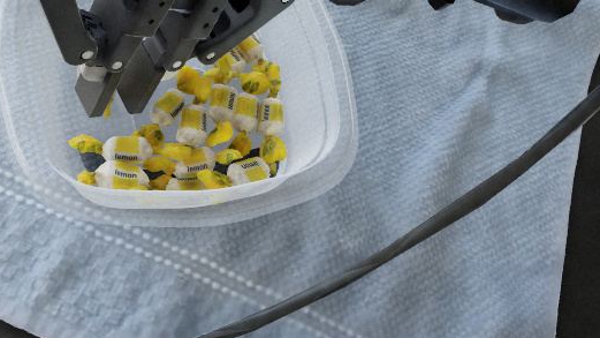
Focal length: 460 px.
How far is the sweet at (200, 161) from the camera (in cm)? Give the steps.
Actual size ≈ 5.0 cm
Edge pixels: (151, 171), (240, 153)
Size in pixels = √((240 − 151)² + (171 − 153)²) = 91 px
Distance from the camera = focal length × actual size / size in pixels = 460 × 5.0 / 91 = 25.3 cm
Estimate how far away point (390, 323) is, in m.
0.25
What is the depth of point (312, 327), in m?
0.24
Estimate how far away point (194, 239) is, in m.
0.25
